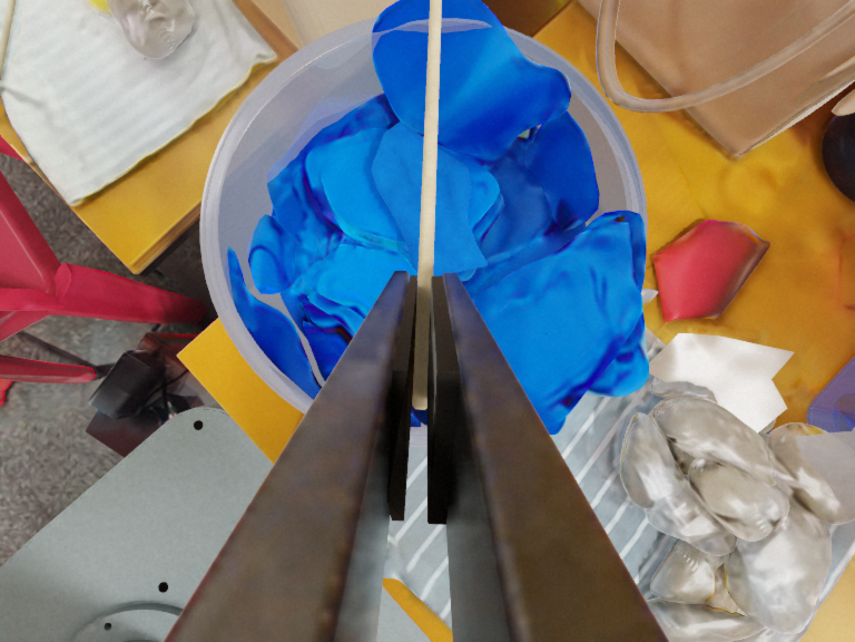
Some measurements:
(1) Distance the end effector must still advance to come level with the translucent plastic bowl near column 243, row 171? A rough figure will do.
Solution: around 11cm
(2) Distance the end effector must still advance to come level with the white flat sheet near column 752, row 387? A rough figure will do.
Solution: around 11cm
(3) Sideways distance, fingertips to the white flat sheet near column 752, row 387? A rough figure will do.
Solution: 24cm to the right
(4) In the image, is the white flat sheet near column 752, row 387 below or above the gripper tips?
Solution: below
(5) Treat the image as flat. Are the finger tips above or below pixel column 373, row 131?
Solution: below
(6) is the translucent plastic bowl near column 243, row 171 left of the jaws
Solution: yes
